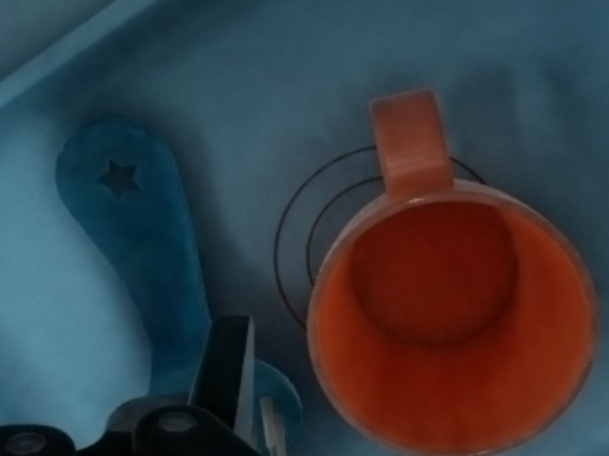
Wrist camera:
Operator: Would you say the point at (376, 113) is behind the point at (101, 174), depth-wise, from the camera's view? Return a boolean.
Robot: false
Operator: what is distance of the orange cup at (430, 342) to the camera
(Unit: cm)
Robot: 21.9
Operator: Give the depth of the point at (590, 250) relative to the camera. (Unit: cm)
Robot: 21.4
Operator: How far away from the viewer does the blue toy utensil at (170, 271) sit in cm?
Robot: 21.1
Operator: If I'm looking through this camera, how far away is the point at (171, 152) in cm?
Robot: 20.7
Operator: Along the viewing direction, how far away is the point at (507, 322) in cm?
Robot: 21.3
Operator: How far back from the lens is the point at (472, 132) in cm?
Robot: 20.5
